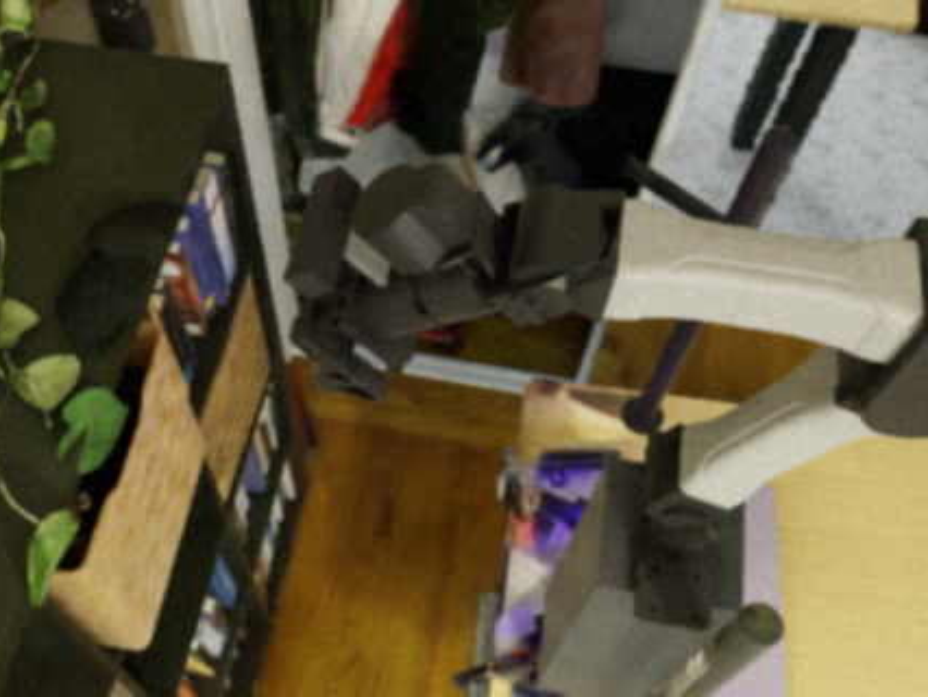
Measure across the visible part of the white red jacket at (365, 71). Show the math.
Physical span ≈ 17.4 cm
Edges: (322, 68), (411, 76)
Span in the image = √((411 - 322)² + (76 - 68)²) = 89 px
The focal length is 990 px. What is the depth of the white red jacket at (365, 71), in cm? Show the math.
Depth = focal length × physical span / span in the image = 990 × 17.4 / 89 = 193.6 cm
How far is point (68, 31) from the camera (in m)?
1.738
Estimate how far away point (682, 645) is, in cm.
107.5
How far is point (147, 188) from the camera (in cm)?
122.6
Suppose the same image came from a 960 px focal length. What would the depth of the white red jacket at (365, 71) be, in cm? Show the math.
Depth = focal length × physical span / span in the image = 960 × 17.4 / 89 = 187.7 cm
